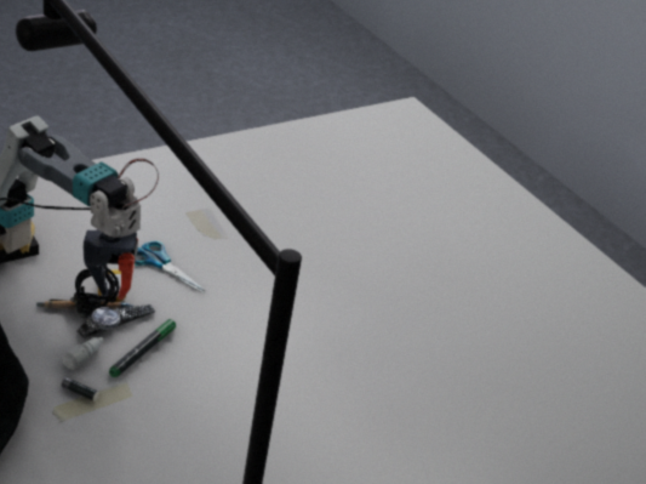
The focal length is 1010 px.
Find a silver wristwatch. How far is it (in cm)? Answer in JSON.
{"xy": [104, 317], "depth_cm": 138.1}
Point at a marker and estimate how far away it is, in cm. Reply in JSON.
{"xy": [139, 349], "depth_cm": 134.0}
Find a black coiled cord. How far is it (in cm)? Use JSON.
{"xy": [113, 284], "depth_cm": 134.4}
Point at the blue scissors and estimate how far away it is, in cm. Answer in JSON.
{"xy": [153, 257], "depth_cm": 150.7}
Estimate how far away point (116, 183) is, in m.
1.244
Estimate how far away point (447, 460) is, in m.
1.268
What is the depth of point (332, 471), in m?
1.233
